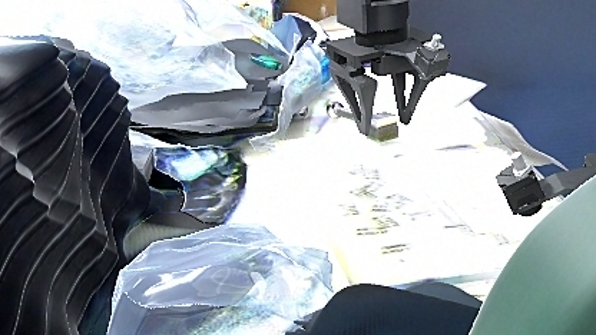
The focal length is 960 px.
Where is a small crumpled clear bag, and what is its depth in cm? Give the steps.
Position in the image: (164, 287)
Endpoints: (111, 303), (332, 276)
Size in the image = √((332 - 111)² + (303 - 276)²) = 223 px
True size ≈ 17.9 cm
Depth = focal length · true size / size in the image = 960 · 17.9 / 223 = 77.1 cm
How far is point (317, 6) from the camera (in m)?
1.510
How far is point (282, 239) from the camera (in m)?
0.880
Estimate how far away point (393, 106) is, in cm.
116.8
